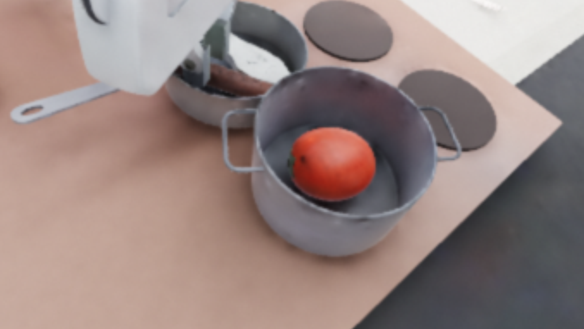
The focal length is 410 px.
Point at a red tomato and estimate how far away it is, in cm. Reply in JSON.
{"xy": [312, 164], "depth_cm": 26.5}
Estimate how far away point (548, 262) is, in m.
0.354
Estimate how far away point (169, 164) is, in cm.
29.9
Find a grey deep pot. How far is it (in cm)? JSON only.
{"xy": [307, 100], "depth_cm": 31.5}
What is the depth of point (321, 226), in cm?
23.5
